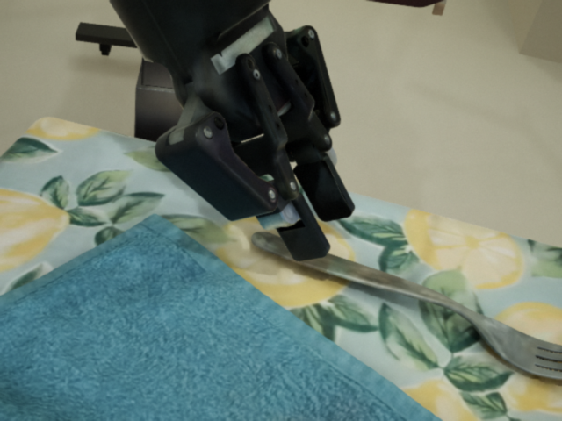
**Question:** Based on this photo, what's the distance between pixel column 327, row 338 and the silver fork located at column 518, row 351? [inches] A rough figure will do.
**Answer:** About 4 inches

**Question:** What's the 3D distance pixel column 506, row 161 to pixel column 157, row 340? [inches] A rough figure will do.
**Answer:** About 67 inches

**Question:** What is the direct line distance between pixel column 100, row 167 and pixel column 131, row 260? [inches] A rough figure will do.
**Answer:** About 4 inches

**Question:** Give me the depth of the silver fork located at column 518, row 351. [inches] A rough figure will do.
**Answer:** About 14 inches

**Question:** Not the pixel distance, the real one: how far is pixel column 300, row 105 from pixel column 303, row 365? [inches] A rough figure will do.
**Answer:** About 5 inches

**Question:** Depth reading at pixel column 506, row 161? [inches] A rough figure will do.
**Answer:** About 74 inches

